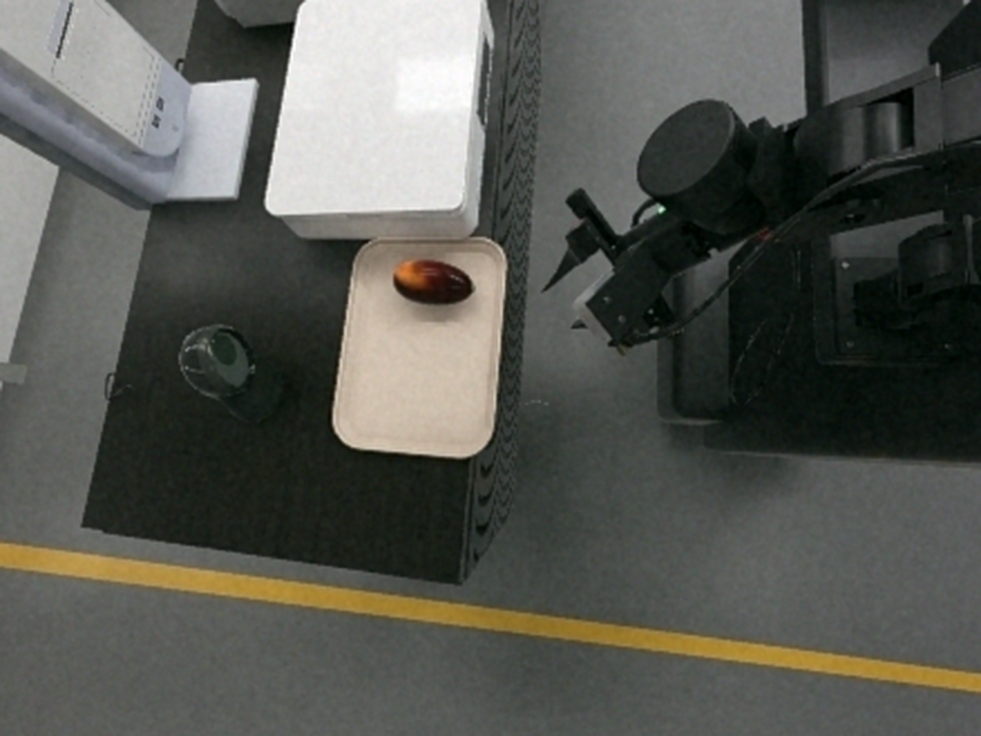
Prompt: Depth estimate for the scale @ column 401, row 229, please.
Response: Maybe 629 mm.

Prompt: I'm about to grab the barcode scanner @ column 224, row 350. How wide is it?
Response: Probably around 93 mm.

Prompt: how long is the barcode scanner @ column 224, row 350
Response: Best guess, 170 mm.

